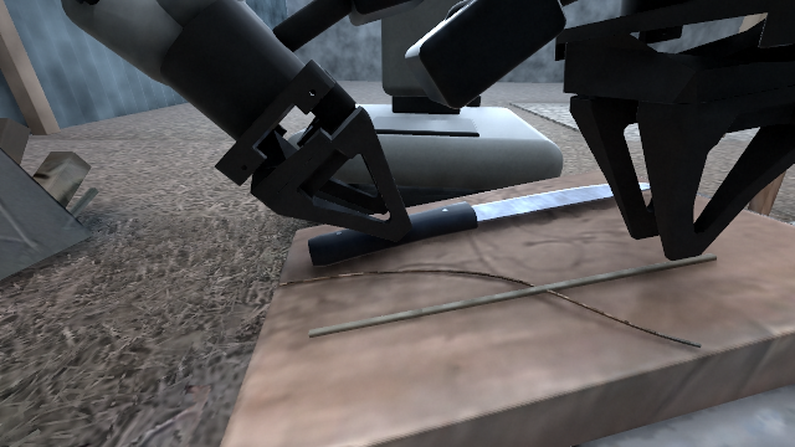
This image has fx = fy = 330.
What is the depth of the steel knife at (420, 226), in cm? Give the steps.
Actual size ≈ 21.8 cm
Endpoints: (309, 253), (604, 183)
Apparent size = √((604 − 309)² + (253 − 183)²) = 303 px
Depth = focal length × actual size ÷ apparent size = 330 × 21.8 ÷ 303 = 23.7 cm
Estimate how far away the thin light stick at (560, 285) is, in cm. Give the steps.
Actual size ≈ 20.0 cm
Endpoints: (308, 334), (716, 256)
Apparent size = √((716 − 308)² + (334 − 256)²) = 415 px
Depth = focal length × actual size ÷ apparent size = 330 × 20.0 ÷ 415 = 15.9 cm
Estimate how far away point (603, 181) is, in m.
0.270
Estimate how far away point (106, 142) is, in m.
1.371
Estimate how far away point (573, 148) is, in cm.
132.7
